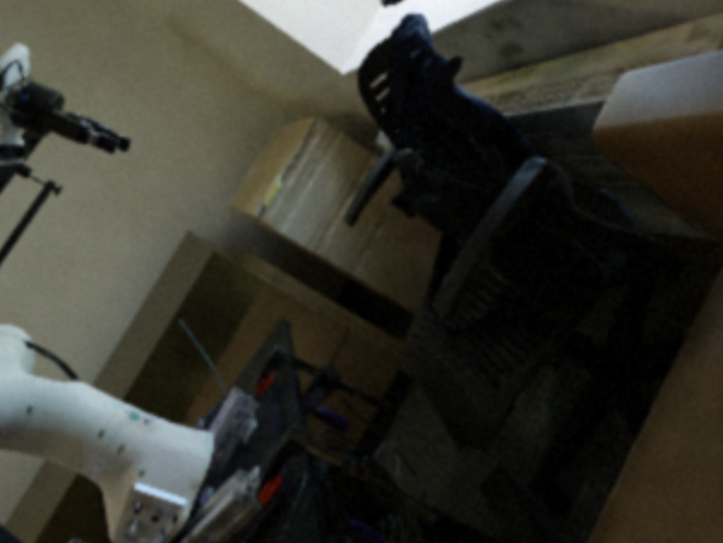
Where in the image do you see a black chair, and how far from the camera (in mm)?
[584,207], 1136 mm

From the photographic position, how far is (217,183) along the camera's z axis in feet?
8.357

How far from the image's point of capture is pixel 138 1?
222.9 centimetres

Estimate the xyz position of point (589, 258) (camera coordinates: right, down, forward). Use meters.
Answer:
(0.311, -0.031, 0.919)

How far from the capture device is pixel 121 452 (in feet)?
3.060

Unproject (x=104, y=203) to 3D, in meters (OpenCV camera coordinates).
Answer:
(-1.000, -0.287, 2.406)

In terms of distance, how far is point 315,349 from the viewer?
1.981 metres

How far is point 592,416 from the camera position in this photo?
1.316m

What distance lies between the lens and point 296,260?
2714 mm

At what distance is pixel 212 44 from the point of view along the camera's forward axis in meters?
2.255

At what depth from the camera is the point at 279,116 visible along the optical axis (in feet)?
8.515
